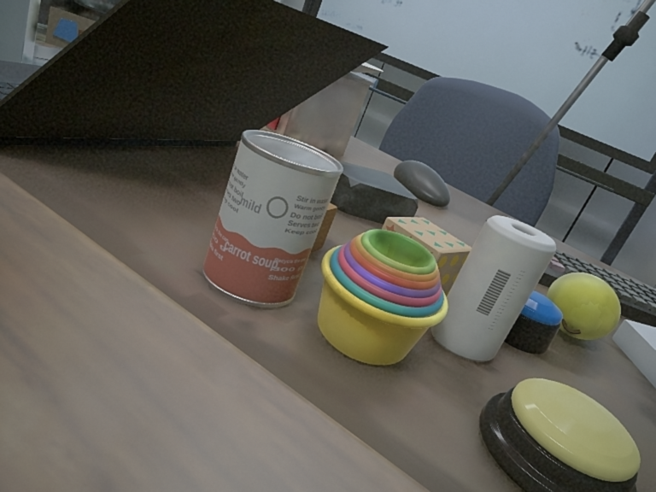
Out of the stacking cup toy at (x=378, y=344) and the yellow ball at (x=584, y=316), the one further from the camera is the yellow ball.
Out of the teal stacking cup at (x=376, y=303) and the point at (x=166, y=181), the one further from the camera is the point at (x=166, y=181).
Out of the purple stacking cup at (x=422, y=294) and the point at (x=188, y=264), the one further from the camera is the point at (x=188, y=264).
Out of the point at (x=120, y=49) and the point at (x=647, y=189), the one further from the camera is the point at (x=647, y=189).
Out of the point at (x=346, y=317) and the point at (x=106, y=405), the one further from the camera is the point at (x=346, y=317).
